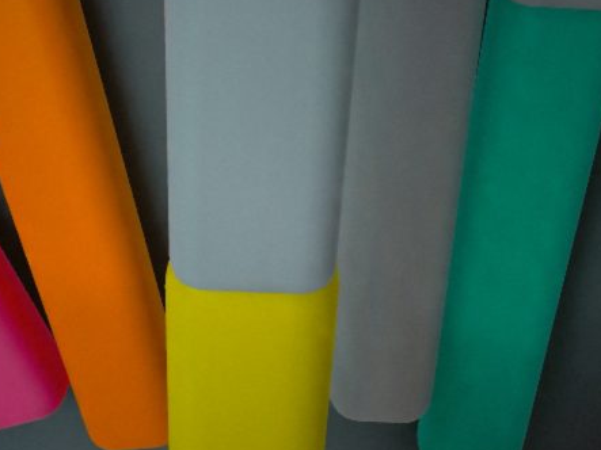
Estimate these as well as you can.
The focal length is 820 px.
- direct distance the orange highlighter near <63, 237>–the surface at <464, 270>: 1.9 inches.
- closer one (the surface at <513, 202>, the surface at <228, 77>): The surface at <228, 77>.
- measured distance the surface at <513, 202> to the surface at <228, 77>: 2.0 inches.
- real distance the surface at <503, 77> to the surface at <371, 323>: 1.3 inches.
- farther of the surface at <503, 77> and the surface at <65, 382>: The surface at <65, 382>.
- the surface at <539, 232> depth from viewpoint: 3.8 inches.
